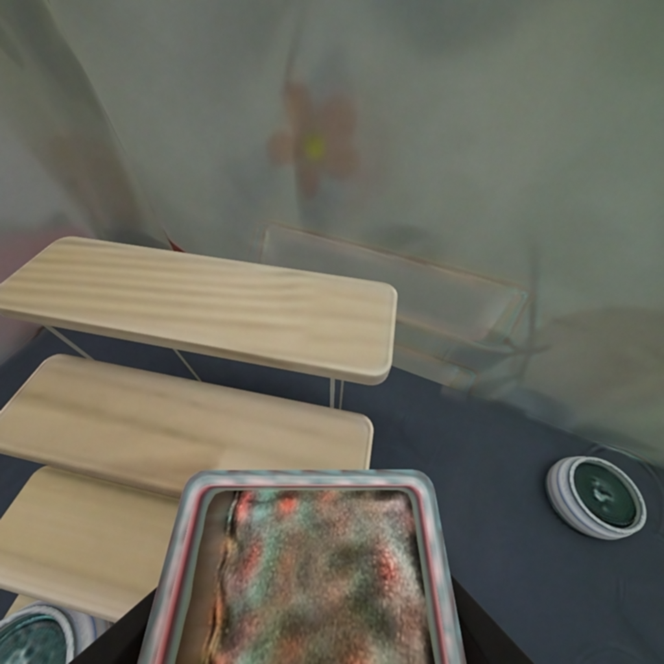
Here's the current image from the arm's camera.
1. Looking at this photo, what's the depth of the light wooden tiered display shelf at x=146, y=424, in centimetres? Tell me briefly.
15.2 centimeters from the camera.
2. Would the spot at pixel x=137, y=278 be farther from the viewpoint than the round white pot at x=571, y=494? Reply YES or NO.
NO
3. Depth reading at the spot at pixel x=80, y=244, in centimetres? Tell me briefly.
About 16.5 centimeters.
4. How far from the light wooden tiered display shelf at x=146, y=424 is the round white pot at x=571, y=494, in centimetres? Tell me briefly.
~32.9 centimeters
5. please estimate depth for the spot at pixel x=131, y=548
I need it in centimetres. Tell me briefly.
About 15.7 centimeters.
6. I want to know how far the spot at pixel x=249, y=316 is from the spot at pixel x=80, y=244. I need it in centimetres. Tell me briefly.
11.9 centimeters
